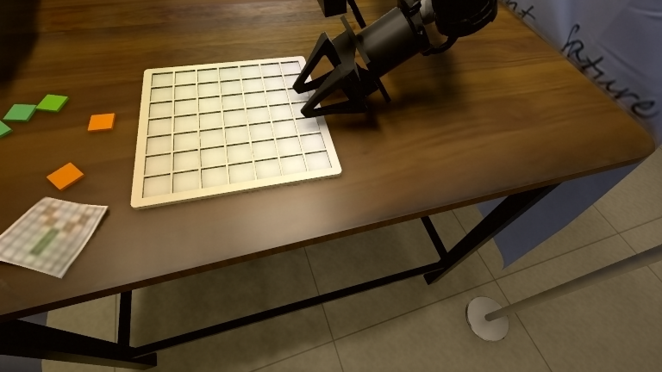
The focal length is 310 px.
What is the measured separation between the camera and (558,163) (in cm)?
40.2

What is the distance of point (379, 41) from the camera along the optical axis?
0.341 metres

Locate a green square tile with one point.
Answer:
[20, 110]

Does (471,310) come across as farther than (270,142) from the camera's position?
Yes

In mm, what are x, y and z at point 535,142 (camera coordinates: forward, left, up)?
(420, -278, 59)

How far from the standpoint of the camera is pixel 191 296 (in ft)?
3.197

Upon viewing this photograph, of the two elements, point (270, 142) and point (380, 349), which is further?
point (380, 349)

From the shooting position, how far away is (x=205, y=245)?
1.003 feet

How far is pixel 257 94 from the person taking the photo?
42.7 cm

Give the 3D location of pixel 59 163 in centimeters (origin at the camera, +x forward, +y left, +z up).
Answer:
(34.5, 30.3, 2.6)

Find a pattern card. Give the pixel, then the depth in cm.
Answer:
[59,225], 30.5 cm

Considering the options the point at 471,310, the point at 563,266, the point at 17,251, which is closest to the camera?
the point at 17,251

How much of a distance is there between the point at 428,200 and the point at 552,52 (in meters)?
0.422

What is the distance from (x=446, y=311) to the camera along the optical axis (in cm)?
100.9

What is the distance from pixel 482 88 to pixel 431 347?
2.634 feet

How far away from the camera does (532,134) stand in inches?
16.83

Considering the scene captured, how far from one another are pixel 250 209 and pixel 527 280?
1.127 meters

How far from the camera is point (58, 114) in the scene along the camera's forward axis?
0.384 meters

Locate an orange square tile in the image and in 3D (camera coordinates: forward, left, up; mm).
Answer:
[65,180], at (330, 284, 6)

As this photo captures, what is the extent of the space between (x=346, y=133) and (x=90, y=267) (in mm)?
304

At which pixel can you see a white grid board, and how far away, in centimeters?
[261,115], 40.5 centimeters
